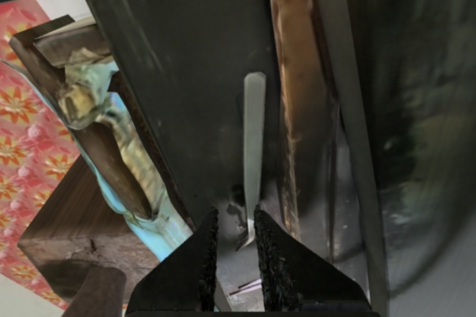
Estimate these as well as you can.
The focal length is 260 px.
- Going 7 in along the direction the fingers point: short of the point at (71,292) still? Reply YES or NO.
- NO
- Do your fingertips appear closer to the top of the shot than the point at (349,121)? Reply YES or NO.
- NO.
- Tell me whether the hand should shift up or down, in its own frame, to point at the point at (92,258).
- In the tool frame, pointing straight at the point at (92,258) requires the gripper to move down.
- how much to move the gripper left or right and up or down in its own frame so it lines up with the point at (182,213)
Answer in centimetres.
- You'd move 5.2 cm to the left and 8.8 cm down.
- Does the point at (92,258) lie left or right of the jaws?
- Left, I think.
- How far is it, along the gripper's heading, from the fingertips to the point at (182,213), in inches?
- 4.2 in in the pointing direction.
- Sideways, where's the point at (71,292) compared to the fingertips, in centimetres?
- Should be 20.3 cm to the left.
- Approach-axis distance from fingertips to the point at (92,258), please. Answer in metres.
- Still 0.093 m.
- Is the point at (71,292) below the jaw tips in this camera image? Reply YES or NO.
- YES.
